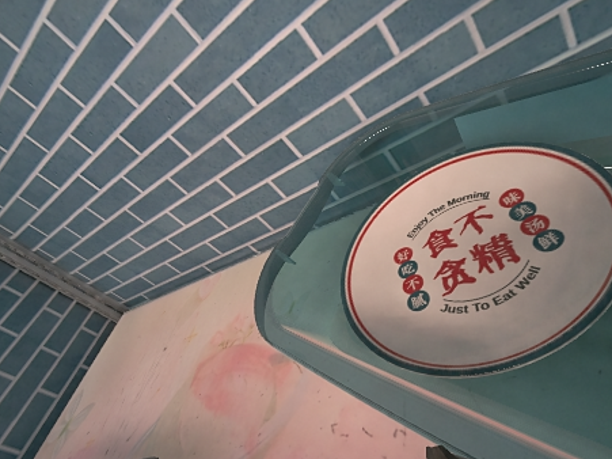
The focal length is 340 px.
Q: Depth estimate for the white plate located at column 513, row 261, please. Answer in mm.
A: 228 mm
Q: Which is farther from the spot the photo was taken from, the point at column 30, row 440 or the point at column 132, row 425?
A: The point at column 30, row 440
Q: Who's farther from the camera here, the point at column 225, row 129 or the point at column 121, row 246?
A: The point at column 121, row 246
Q: camera to the point at column 451, row 41 longer than camera to the point at column 430, row 371? (yes/no)
A: Yes
Q: distance camera the point at column 111, row 109
Answer in mm.
A: 413 mm
Q: Distance of the white plate located at column 513, row 261 relative to the point at column 225, row 129 in mm?
A: 330 mm
